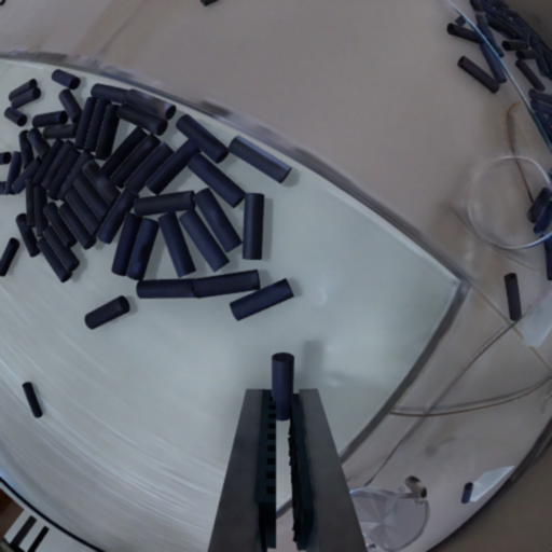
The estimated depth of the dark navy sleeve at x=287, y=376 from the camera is seven centimetres.
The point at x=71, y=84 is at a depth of seven centimetres.
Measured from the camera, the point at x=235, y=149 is eight centimetres away.
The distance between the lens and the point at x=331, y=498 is four centimetres.
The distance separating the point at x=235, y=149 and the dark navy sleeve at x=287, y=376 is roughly seven centimetres.
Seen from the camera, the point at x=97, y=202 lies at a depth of eight centimetres.
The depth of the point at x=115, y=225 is eight centimetres.
